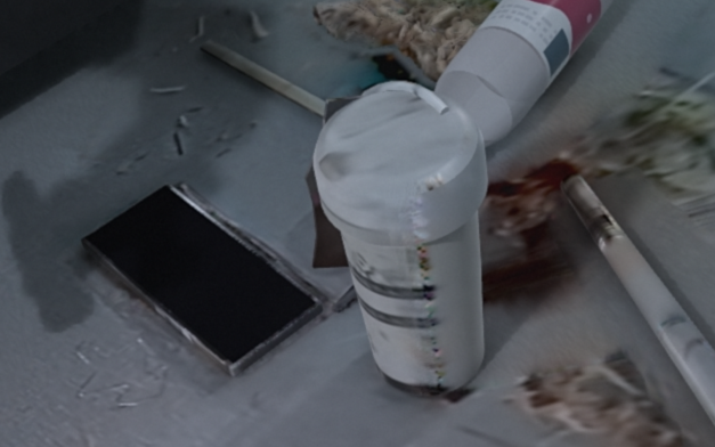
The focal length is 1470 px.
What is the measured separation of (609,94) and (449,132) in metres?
0.32

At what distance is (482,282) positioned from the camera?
944 millimetres

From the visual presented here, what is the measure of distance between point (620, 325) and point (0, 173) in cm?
46.3

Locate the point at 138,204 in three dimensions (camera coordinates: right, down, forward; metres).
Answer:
(-0.149, -0.013, 1.021)

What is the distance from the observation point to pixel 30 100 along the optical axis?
113.3 cm

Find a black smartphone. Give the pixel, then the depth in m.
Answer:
[218, 269], 0.968 m

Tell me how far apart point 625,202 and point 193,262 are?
29.0 cm

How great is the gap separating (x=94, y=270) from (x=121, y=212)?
47 millimetres

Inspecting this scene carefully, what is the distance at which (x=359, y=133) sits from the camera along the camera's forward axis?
78.1 cm

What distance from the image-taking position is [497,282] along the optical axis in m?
0.94

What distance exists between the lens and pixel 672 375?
87.0 centimetres

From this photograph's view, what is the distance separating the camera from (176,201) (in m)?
1.02

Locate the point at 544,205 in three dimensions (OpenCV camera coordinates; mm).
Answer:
(126, -12, 985)

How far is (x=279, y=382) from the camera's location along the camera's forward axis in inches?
35.76

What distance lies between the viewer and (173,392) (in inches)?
35.99
